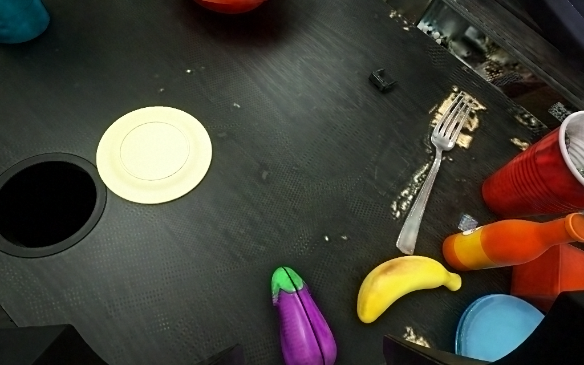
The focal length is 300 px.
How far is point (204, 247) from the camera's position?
24.4 cm

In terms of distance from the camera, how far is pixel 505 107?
1.170 feet

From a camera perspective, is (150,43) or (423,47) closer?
(150,43)

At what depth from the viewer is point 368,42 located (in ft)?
1.18

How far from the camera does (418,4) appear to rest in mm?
1577

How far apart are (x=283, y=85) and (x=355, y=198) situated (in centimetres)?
14.2

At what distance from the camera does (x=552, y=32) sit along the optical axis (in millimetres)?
288

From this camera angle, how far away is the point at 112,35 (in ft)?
1.00

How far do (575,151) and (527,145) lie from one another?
0.08 metres

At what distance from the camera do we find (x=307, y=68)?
32.9 centimetres

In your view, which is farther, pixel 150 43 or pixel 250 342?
pixel 150 43

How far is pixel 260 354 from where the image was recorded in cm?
22.2

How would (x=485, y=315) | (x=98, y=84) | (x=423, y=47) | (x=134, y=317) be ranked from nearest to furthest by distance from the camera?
(x=134, y=317), (x=485, y=315), (x=98, y=84), (x=423, y=47)

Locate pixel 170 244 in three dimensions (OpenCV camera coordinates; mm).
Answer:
(-98, 51, 240)

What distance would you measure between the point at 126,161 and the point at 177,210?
6.1cm

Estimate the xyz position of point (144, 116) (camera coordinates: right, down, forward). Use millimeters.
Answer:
(-136, -61, 273)

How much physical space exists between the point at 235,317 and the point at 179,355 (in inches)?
1.78
